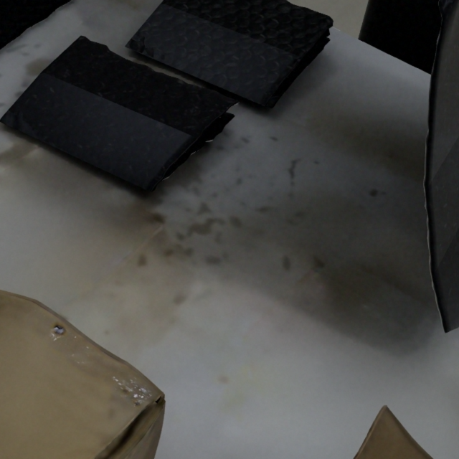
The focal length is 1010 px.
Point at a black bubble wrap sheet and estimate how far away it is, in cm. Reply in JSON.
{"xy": [105, 128], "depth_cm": 71.4}
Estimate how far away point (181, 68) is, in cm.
78.8
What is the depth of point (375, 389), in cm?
60.1
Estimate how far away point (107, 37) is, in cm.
81.8
